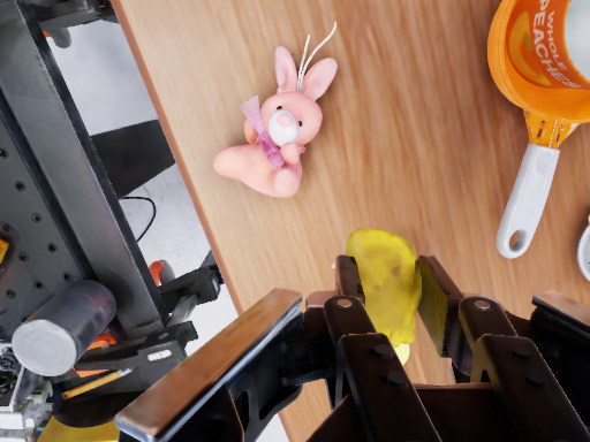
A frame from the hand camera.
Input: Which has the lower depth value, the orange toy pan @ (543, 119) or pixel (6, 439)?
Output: orange toy pan @ (543, 119)
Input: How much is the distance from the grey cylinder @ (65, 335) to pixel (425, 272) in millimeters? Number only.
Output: 237
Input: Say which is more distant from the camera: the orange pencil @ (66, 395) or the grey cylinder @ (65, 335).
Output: orange pencil
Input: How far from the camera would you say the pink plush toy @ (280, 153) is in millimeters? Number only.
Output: 233
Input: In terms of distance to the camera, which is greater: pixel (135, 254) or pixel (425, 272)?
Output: pixel (135, 254)
